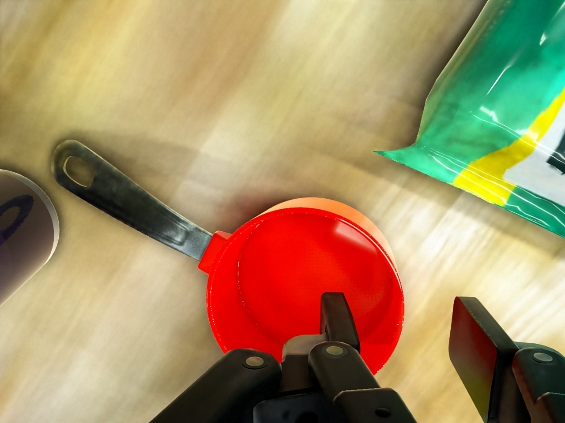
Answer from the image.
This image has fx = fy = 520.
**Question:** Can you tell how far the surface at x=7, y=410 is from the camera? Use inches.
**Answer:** It's roughly 9.5 in from the lens.

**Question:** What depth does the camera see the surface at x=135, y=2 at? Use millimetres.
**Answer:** About 197 mm.

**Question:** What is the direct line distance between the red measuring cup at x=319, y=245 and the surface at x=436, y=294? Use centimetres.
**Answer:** It's about 6.4 cm.

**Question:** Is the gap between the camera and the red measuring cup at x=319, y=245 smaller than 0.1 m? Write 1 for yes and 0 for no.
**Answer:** 0

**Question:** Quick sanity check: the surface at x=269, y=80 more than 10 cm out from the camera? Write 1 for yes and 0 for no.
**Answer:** 1

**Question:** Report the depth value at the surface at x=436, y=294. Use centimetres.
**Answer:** It's 23.7 cm away.

